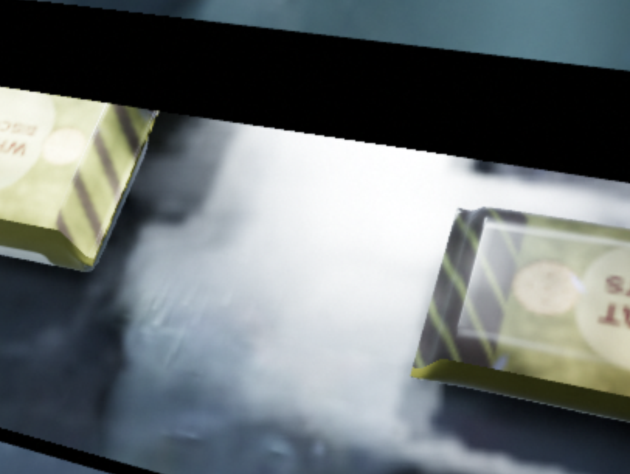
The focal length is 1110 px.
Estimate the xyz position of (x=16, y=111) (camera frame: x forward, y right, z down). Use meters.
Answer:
(0.665, -0.181, -0.076)

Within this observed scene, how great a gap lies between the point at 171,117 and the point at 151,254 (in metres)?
0.102

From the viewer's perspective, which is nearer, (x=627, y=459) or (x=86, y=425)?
(x=627, y=459)

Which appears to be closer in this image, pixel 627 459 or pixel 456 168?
pixel 627 459

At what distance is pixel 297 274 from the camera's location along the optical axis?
64.3cm

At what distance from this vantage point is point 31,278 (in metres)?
0.674

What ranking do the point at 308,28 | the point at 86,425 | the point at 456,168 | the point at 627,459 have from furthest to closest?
the point at 456,168, the point at 86,425, the point at 627,459, the point at 308,28

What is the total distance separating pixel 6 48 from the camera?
0.260 meters

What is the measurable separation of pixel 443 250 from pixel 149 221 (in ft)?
0.594

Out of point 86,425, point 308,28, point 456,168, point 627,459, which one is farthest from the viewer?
point 456,168

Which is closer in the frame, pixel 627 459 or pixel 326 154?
pixel 627 459

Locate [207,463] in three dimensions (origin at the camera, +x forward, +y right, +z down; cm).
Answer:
(59.3, -5.8, 12.2)

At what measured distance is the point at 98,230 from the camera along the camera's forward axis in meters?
0.644

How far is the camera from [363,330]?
0.617 m

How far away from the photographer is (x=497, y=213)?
59.6 centimetres

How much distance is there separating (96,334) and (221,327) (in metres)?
0.076

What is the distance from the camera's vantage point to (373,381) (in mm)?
601

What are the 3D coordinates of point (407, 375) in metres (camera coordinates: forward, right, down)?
(0.599, 0.049, 0.074)

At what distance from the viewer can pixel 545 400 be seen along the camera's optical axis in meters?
0.559

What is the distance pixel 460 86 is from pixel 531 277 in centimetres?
36.4

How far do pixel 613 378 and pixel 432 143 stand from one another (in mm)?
332

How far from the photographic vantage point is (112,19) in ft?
0.774

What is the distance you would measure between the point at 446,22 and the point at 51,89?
0.105 meters
